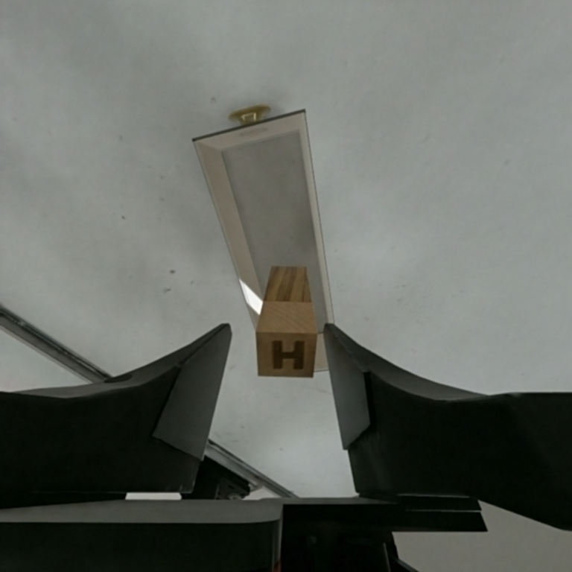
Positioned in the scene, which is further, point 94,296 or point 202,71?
point 94,296

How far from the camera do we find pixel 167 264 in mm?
254

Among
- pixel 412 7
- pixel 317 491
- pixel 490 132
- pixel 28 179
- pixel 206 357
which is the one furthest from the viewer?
pixel 317 491

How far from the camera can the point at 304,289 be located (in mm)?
146

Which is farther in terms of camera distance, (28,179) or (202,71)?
(28,179)

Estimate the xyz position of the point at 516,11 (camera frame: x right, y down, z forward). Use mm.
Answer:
(166, -198, 161)

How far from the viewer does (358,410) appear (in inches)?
3.17

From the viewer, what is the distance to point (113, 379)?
0.067 m

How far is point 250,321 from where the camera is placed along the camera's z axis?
28.5 cm

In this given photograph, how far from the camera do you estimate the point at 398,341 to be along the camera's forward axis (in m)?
0.293

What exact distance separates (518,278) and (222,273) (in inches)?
13.16

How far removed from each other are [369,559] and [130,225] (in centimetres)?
28.9

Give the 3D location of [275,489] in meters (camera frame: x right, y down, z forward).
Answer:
(-0.024, 0.454, 0.497)

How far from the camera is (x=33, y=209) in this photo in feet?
0.759

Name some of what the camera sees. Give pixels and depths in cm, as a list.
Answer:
- wood block (293, 278): 16.1 cm
- wooden cube (291, 340): 10.7 cm

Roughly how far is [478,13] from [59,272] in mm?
456

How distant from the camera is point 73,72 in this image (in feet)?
0.599

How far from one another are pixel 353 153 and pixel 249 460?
522 mm
